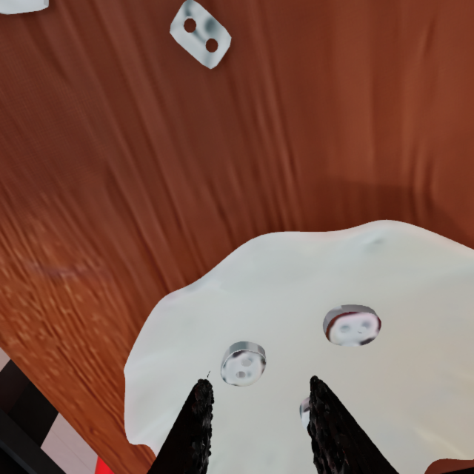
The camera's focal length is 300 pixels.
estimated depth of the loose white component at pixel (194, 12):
9.3 centimetres
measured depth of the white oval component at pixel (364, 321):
14.3 centimetres
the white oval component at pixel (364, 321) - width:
2.7 centimetres
